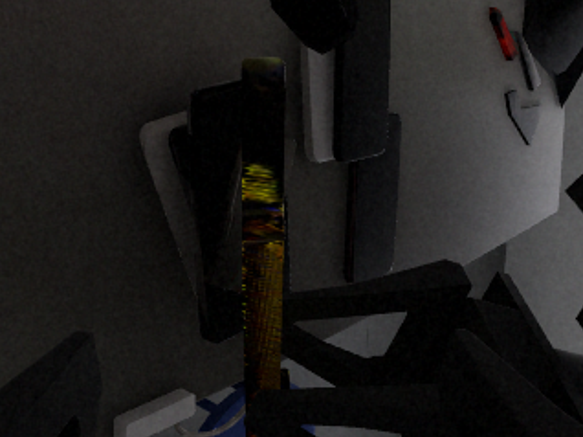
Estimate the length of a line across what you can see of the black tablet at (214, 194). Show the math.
Actual size ≈ 16.5 cm
Endpoints: (214, 84), (216, 344)
Size in pixels = √((216 - 214)² + (344 - 84)²) = 260 px
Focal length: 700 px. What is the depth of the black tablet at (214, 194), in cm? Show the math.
Distance = focal length · actual size / size in pixels = 700 · 16.5 / 260 = 44.4 cm
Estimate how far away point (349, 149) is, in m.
0.55
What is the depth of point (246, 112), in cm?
17.3
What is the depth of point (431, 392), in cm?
19.4
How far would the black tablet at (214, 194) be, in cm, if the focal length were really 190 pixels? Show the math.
Distance = focal length · actual size / size in pixels = 190 · 16.5 / 260 = 12.1 cm
